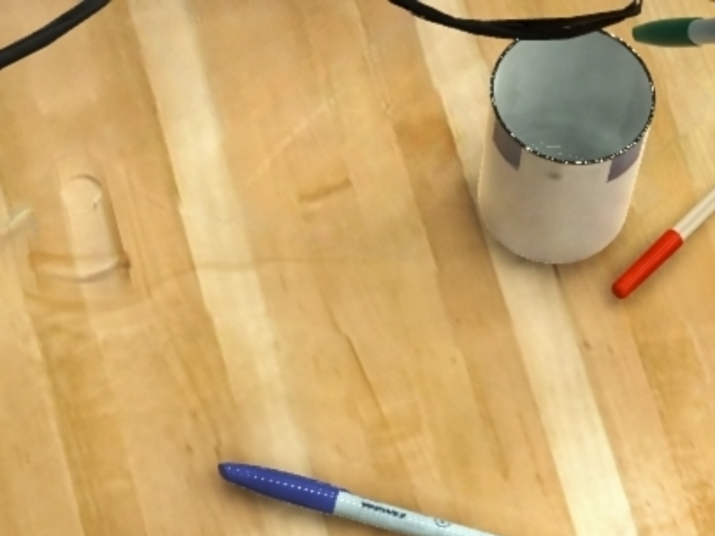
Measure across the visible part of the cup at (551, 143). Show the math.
Actual size ≈ 7.0 cm
Edges: (485, 136), (642, 154)
Apparent size = √((642 − 485)² + (154 − 136)²) = 158 px
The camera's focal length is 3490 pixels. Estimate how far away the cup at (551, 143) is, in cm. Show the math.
Depth = focal length × actual size / apparent size = 3490 × 7.0 / 158 = 154.6 cm
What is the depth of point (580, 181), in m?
1.522
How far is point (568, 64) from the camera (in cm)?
156.6
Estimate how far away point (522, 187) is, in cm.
153.7
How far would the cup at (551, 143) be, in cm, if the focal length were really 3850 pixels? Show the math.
Depth = focal length × actual size / apparent size = 3850 × 7.0 / 158 = 170.6 cm
